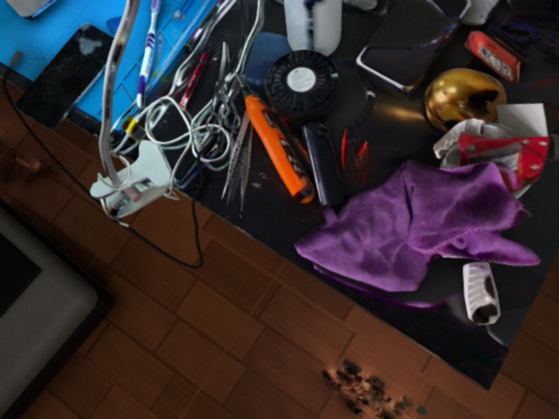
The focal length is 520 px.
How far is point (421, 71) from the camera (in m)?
0.660
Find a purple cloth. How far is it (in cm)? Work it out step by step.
Location: (430, 223)
Endpoints: (296, 249), (520, 202)
Apparent size = √((520 − 296)² + (249 − 202)²) = 229 px
Actual size ≈ 24.9 cm
Depth = focal length × actual size / apparent size = 520 × 24.9 / 229 = 56.5 cm
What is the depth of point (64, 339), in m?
1.221
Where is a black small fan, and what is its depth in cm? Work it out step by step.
Location: (317, 78)
Endpoints: (269, 101), (335, 68)
Apparent size = √((335 − 269)² + (101 − 68)²) = 74 px
Actual size ≈ 9.5 cm
Depth = focal length × actual size / apparent size = 520 × 9.5 / 74 = 66.8 cm
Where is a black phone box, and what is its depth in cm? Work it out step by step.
Location: (416, 46)
Endpoints: (395, 5), (441, 51)
Apparent size = √((441 − 395)² + (51 − 5)²) = 65 px
Actual size ≈ 8.8 cm
Depth = focal length × actual size / apparent size = 520 × 8.8 / 65 = 70.4 cm
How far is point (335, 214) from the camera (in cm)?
61.9
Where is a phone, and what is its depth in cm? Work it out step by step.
Location: (58, 74)
Endpoints: (33, 118), (104, 32)
Apparent size = √((104 − 33)² + (118 − 32)²) = 112 px
Actual size ≈ 16.1 cm
Depth = focal length × actual size / apparent size = 520 × 16.1 / 112 = 74.8 cm
